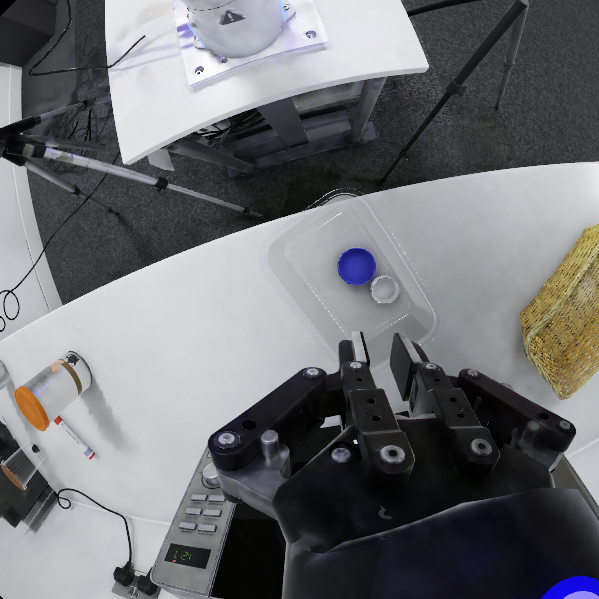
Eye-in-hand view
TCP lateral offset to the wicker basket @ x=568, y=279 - 25 centimetres right
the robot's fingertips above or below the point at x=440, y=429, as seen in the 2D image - above
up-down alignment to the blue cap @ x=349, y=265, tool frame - 2 centimetres up
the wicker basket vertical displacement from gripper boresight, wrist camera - 2 centimetres up
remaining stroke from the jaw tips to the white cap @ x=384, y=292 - 16 centimetres
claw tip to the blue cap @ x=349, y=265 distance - 16 centimetres
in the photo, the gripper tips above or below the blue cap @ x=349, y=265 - below
